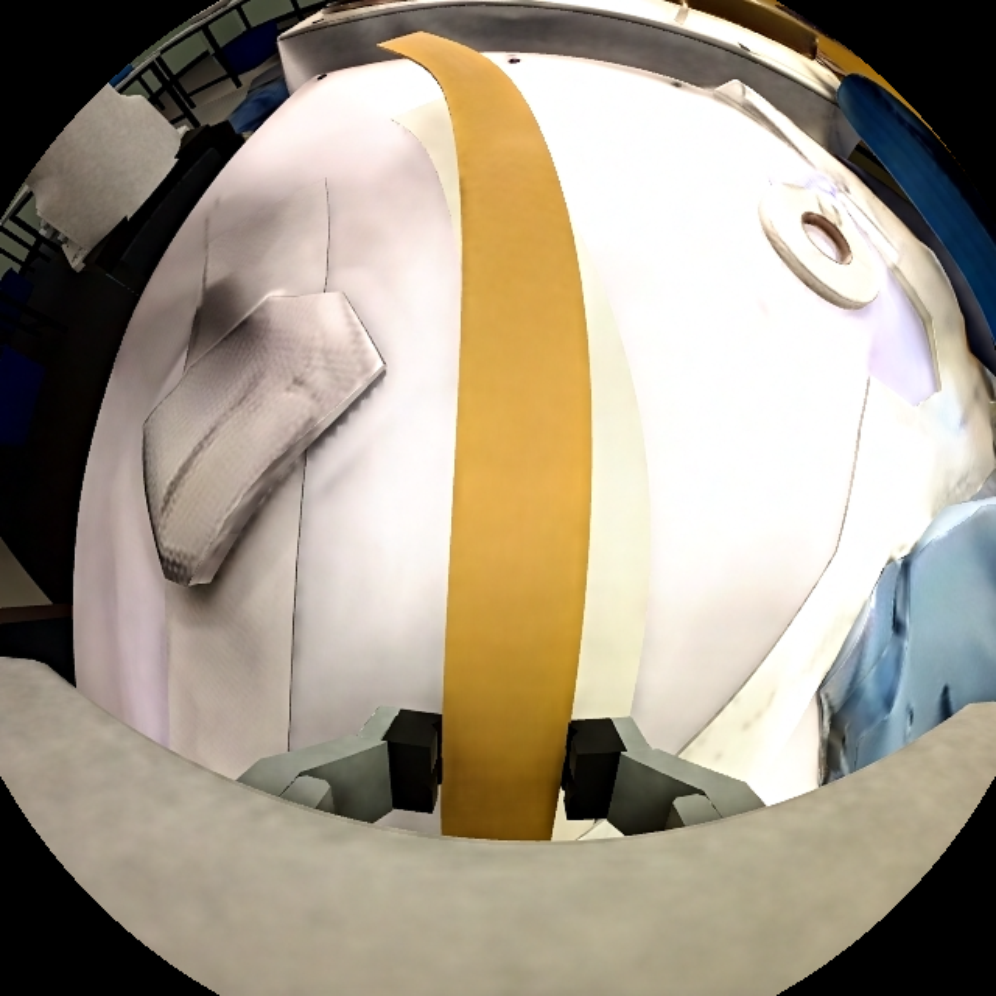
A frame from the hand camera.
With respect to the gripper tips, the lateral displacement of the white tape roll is 16 cm right.
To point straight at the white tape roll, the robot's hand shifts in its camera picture up.
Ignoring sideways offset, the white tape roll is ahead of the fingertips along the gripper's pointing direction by 5 cm.
